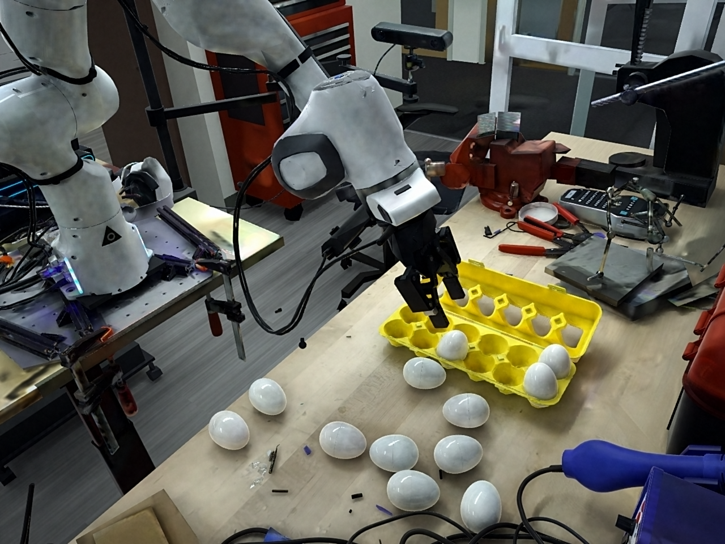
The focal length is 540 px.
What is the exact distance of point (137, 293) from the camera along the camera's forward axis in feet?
3.513

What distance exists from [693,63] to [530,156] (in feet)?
1.147

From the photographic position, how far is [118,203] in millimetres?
998

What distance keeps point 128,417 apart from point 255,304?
0.741m

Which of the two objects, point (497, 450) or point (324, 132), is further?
point (497, 450)

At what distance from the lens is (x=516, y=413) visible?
0.757 m

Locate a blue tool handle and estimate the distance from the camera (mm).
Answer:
[598, 457], 598 mm

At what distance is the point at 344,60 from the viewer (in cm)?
125.0

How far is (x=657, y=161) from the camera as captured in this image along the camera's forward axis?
1.203m

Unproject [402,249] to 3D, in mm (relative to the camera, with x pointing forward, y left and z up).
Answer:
(704, -52, 30)

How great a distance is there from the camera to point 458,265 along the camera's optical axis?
95.6cm

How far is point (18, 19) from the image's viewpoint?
732 millimetres

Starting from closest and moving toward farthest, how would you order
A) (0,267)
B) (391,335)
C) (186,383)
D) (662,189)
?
(391,335) → (0,267) → (662,189) → (186,383)

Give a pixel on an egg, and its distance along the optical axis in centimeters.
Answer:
(446, 348), 80.1 centimeters

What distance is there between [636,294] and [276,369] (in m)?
0.612

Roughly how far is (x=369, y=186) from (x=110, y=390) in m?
0.728

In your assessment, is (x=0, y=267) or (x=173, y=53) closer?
(x=173, y=53)

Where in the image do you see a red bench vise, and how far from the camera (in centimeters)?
(508,184), 120.9 centimeters

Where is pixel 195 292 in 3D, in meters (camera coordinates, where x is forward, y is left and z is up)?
(1.085, 0.334, -0.040)

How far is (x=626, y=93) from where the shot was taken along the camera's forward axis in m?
1.103
